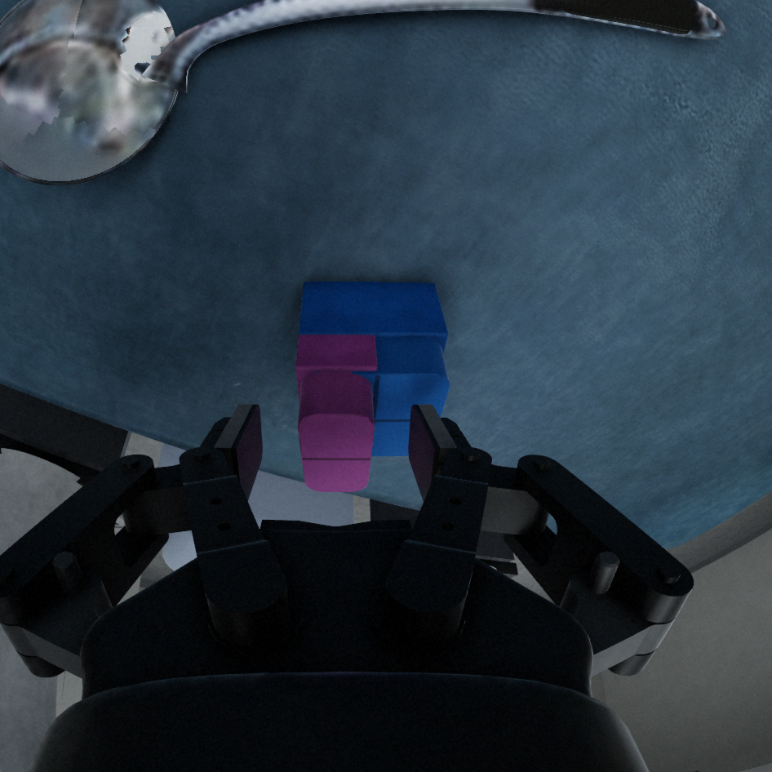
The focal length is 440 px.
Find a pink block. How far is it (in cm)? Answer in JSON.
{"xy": [328, 454], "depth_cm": 17.4}
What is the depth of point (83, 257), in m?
0.19
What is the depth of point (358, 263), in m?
0.20
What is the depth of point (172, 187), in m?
0.17
